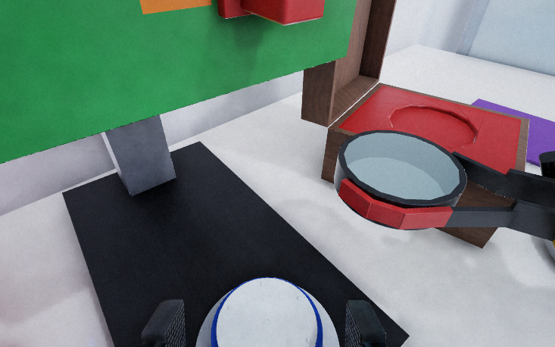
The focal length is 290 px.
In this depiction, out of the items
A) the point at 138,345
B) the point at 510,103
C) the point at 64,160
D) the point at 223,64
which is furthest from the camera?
the point at 510,103

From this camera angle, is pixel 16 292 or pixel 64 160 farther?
pixel 64 160

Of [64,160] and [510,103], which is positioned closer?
[64,160]

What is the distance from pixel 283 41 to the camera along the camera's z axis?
71 millimetres

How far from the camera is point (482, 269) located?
0.565 ft

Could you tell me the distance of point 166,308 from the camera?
10.1 centimetres

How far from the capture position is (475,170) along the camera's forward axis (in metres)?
0.134

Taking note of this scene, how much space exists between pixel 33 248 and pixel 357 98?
24.3 cm

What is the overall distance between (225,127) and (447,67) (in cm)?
34.2

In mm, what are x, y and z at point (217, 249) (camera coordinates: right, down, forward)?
(-34, 43, 164)

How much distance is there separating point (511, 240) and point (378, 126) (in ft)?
0.359

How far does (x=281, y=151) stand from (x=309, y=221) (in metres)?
0.083

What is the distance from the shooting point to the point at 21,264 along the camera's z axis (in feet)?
0.552

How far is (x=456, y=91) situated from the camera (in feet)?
1.192

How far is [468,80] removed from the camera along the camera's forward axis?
0.390 meters

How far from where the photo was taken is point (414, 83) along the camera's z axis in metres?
0.380

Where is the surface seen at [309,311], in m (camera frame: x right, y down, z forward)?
(0.013, 0.055, 0.118)
